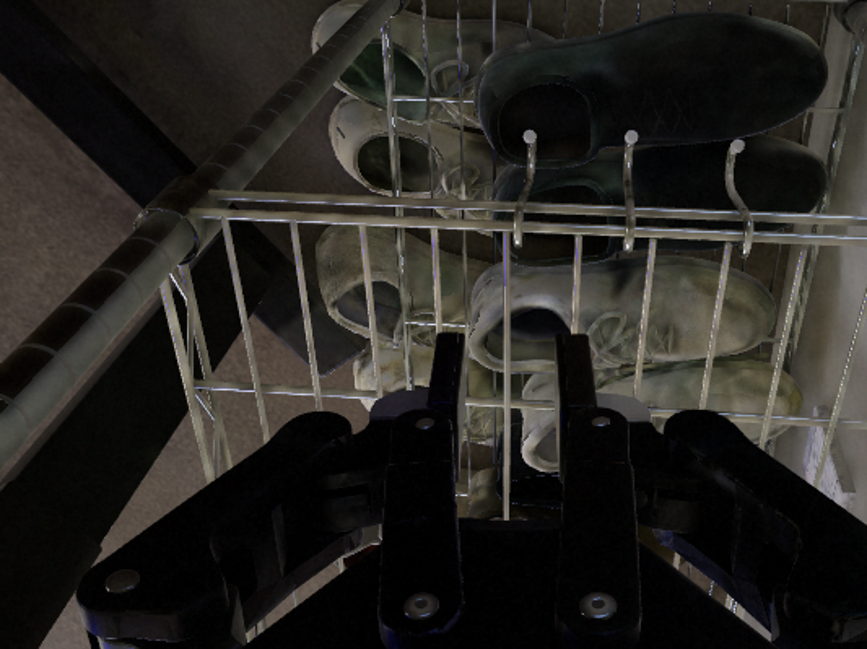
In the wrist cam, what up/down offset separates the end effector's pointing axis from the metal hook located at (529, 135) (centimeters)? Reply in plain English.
In the wrist view, the vertical jog that puts the tool tip in line with the metal hook located at (529, 135) is 0.9 cm up.
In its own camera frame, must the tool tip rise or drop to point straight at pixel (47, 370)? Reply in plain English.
The gripper, to aim squarely at pixel (47, 370), must move in the image down.
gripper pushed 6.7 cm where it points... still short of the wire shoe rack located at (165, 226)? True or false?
True.
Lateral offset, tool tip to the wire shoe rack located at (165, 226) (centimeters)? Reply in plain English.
The lateral move that lines the hand up with the wire shoe rack located at (165, 226) is 14.4 cm to the left.
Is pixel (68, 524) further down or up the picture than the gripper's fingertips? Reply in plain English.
Pixel (68, 524) is further down in the picture.
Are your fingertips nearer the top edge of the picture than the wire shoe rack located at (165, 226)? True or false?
False.
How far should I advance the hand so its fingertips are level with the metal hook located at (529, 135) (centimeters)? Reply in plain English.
Counting only the direction the gripper points, the metal hook located at (529, 135) is ahead of the jaw tips by 19.0 cm.
